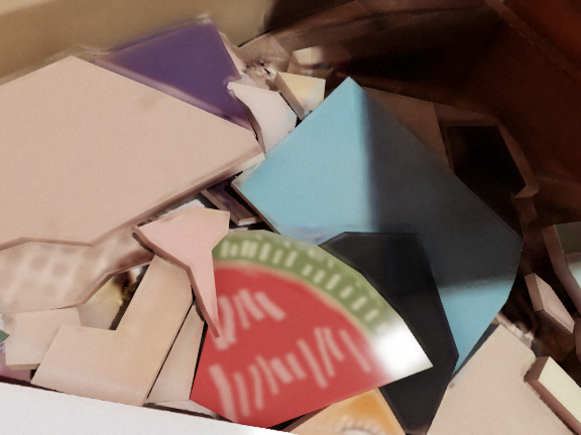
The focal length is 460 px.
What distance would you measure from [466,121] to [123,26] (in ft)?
0.51

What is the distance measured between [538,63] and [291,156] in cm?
13.4

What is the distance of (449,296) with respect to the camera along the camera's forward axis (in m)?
0.17

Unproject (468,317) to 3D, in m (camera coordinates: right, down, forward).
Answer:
(0.064, 0.036, 0.166)

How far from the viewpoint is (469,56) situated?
0.23 meters

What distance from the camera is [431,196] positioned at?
0.17 meters

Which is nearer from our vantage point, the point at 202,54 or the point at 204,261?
the point at 204,261

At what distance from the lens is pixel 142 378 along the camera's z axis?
0.14 metres

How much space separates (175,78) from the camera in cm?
16.9

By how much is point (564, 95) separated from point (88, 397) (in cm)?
22.5

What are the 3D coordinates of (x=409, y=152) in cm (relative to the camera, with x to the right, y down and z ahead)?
(4.4, -2.4, 17.0)

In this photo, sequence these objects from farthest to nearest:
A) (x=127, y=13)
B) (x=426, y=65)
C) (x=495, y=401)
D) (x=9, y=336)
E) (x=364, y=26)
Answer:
(x=364, y=26)
(x=426, y=65)
(x=127, y=13)
(x=495, y=401)
(x=9, y=336)

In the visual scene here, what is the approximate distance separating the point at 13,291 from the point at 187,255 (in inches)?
2.18

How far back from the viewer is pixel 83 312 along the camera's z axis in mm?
156

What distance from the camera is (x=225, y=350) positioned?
0.14 m

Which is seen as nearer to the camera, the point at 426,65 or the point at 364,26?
the point at 426,65

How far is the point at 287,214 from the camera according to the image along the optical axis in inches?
6.29
